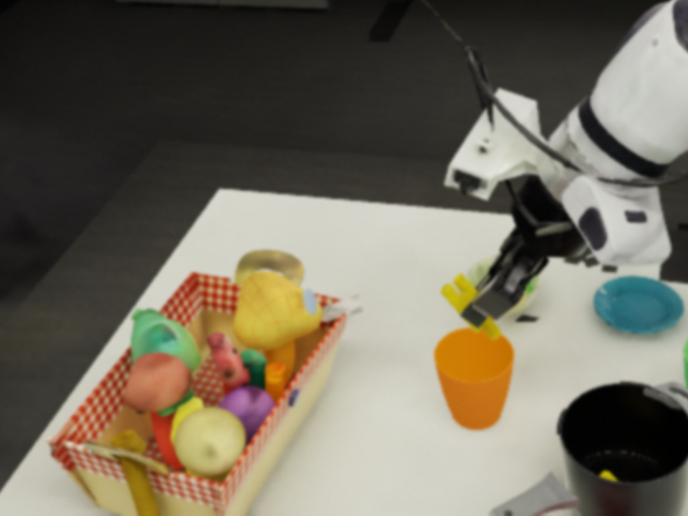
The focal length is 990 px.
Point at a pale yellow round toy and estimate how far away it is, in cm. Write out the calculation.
Location: (206, 455)
Edges: (189, 470), (229, 411)
Size in the image = sqrt((229 - 189)^2 + (470 - 411)^2) = 71 px
Real size ≈ 5.9 cm
Depth = focal length * real size / size in the image = 990 * 5.9 / 71 = 82.3 cm
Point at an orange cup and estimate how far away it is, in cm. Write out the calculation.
Location: (471, 379)
Edges: (437, 378), (510, 378)
Size in the image = 510 - 437 = 73 px
Real size ≈ 6.9 cm
Depth = focal length * real size / size in the image = 990 * 6.9 / 73 = 93.6 cm
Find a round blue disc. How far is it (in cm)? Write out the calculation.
Location: (627, 304)
Edges: (593, 304), (682, 304)
Size in the image = 682 - 593 = 89 px
Real size ≈ 9.8 cm
Depth = focal length * real size / size in the image = 990 * 9.8 / 89 = 109.0 cm
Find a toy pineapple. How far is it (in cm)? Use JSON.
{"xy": [289, 314], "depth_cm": 93.7}
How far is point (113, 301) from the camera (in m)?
2.430
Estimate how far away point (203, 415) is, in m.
0.838
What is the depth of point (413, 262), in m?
1.213
